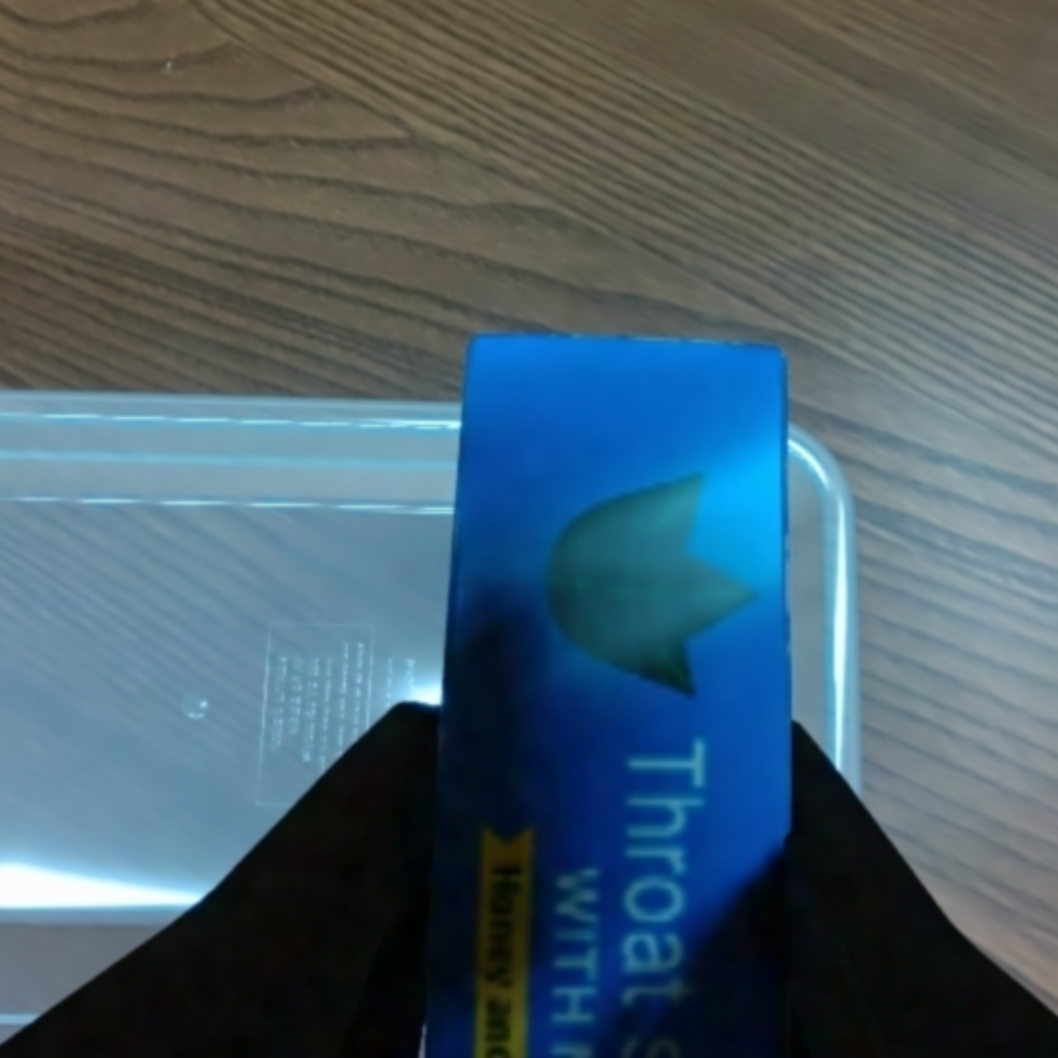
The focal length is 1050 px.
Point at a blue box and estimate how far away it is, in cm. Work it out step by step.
Position in the image: (680, 694)
Opposite edges: (438, 756), (791, 758)
Size in the image = √((791 − 438)² + (758 − 756)²) = 353 px
Real size ≈ 2.6 cm
Depth = focal length × real size ÷ size in the image = 1050 × 2.6 ÷ 353 = 7.7 cm
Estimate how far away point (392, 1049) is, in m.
0.082
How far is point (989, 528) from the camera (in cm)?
30.4
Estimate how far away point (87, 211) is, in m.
0.314
